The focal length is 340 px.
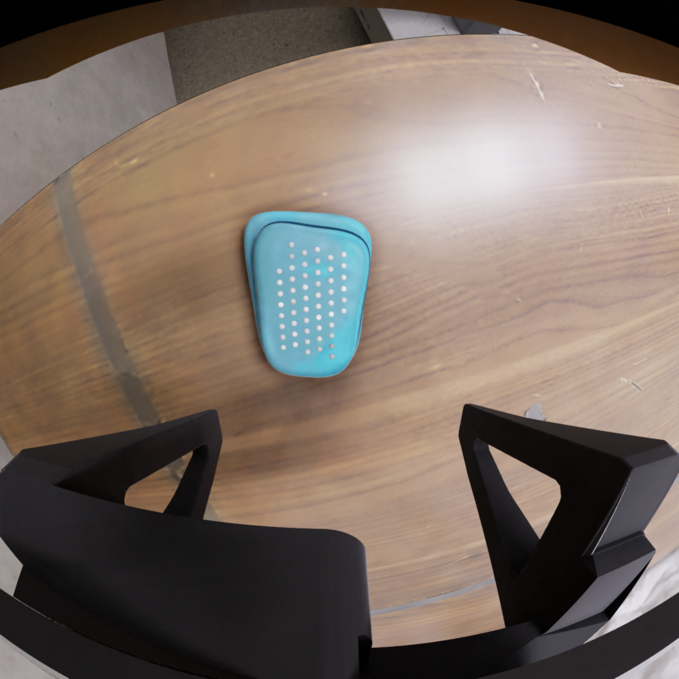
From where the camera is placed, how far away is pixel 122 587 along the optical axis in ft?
0.095

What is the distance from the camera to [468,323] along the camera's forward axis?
198mm

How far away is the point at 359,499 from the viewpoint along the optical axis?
0.239 meters

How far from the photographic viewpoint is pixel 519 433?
0.253 ft

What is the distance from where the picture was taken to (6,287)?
0.184 metres

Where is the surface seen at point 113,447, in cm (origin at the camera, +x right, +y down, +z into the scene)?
(-4.9, 2.3, 6.0)

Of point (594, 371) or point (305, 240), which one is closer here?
point (305, 240)

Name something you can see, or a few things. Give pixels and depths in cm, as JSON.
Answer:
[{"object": "teal case", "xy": [304, 293], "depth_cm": 16.8}]

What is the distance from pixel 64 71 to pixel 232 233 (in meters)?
0.641

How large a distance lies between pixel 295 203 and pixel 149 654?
0.188m

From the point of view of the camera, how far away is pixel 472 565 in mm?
273

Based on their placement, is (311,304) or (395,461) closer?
(311,304)

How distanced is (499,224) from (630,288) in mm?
127

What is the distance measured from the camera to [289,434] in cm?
22.0

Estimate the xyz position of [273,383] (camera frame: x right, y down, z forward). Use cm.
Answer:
(-4.1, 2.7, 20.8)

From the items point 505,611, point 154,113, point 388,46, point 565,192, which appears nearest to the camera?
point 505,611

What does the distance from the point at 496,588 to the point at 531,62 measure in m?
0.488

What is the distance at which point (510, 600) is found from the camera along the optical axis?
0.068 m
